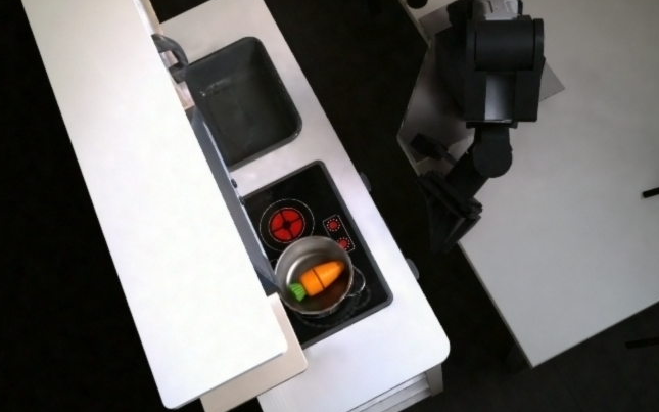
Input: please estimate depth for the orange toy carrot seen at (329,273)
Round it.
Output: Roughly 104 cm.
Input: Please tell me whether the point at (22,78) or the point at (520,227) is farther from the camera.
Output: Probably the point at (22,78).
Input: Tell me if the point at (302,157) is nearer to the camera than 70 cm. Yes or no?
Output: No
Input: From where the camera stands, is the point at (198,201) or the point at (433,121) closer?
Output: The closer one is the point at (198,201).
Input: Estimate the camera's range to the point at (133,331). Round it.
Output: The depth is 168 cm.
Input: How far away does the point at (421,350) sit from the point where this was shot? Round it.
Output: 101 cm, roughly.
